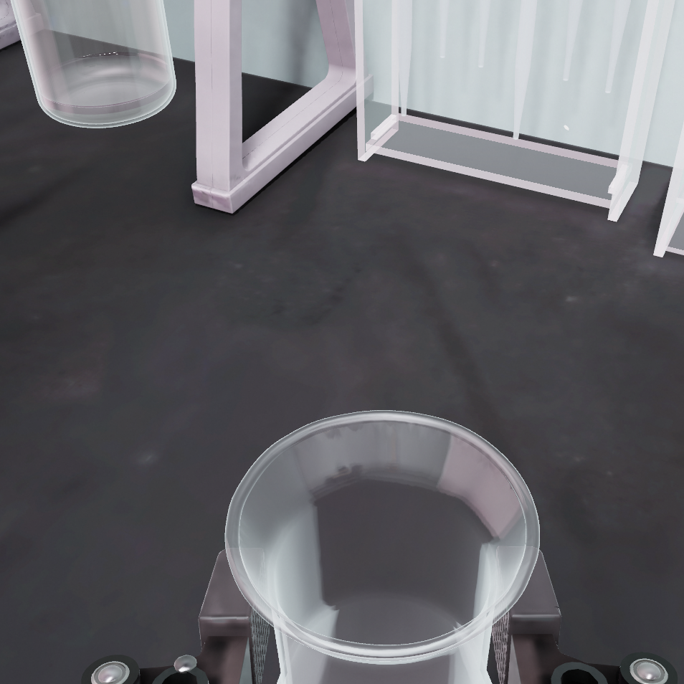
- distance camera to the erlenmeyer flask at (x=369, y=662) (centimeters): 11.8
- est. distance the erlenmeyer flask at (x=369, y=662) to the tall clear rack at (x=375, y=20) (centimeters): 42.5
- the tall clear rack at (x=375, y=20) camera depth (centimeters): 48.4
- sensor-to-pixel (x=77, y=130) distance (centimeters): 56.4
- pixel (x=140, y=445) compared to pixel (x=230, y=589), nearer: pixel (x=230, y=589)
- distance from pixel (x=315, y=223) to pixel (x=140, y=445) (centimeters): 17.2
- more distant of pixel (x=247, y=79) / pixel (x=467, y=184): pixel (x=247, y=79)
